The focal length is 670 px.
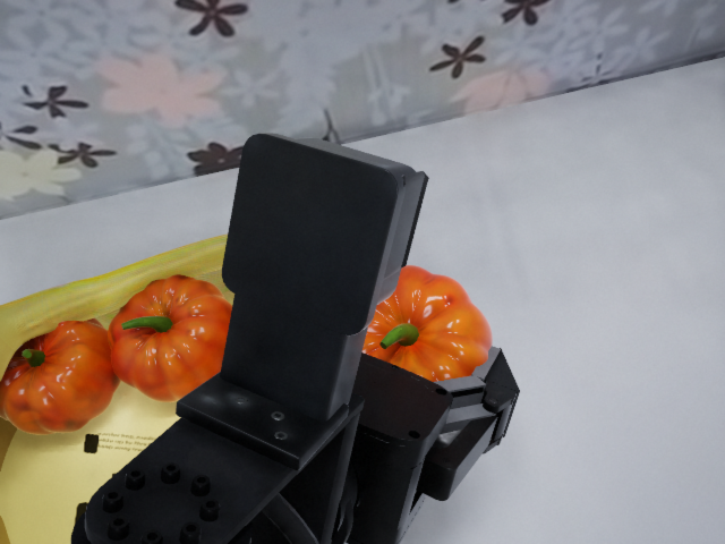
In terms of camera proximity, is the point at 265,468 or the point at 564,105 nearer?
the point at 265,468

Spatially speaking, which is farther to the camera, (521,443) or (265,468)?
(521,443)

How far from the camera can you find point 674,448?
0.42 m

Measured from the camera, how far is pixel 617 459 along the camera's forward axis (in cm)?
42.1

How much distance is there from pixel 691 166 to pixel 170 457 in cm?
46.5

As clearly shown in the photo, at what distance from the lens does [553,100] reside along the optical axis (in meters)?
0.55

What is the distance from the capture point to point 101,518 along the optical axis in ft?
0.50

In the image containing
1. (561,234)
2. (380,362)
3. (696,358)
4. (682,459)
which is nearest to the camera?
(380,362)

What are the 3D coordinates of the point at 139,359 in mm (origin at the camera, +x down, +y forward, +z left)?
(56, 429, 141)

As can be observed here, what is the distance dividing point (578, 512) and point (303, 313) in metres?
0.30

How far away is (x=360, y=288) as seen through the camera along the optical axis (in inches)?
7.02

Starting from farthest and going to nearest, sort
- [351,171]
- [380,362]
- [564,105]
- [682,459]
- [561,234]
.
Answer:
[564,105] > [561,234] > [682,459] > [380,362] > [351,171]

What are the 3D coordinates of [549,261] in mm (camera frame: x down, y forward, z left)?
(-8, 488, -136)

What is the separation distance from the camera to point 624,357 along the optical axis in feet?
1.47

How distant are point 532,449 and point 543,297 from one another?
107 millimetres

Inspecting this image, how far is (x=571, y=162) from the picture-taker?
0.52m

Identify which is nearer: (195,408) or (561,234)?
(195,408)

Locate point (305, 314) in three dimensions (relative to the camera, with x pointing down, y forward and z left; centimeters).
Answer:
(1.2, 18.6, 1.6)

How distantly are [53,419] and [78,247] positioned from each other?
0.17 meters

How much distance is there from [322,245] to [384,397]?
0.10 metres

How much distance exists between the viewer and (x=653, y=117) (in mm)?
532

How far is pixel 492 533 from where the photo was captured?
412 mm

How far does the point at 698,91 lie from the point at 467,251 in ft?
0.76
